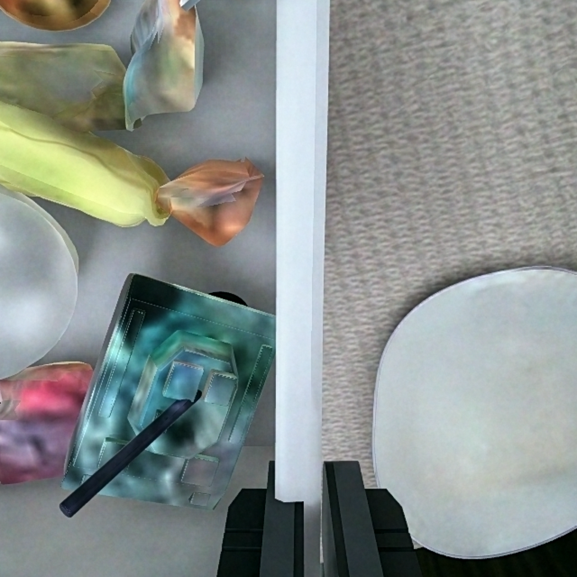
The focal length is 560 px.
The depth of the teal packet at pixel (166, 447) is 10.7 cm.
From the viewpoint of this photo, the orange-brown sweet wrapper at pixel (227, 197) is 10.0 cm away.
The depth of the point at (95, 307) is 14.0 cm.
The point at (402, 341) is farther from the camera than the point at (253, 464) by 18.9 cm.
The distance from the camera to the wrapped sweet at pixel (148, 78) is 9.2 cm.
In camera coordinates, the point at (304, 474) has a depth of 9.7 cm.
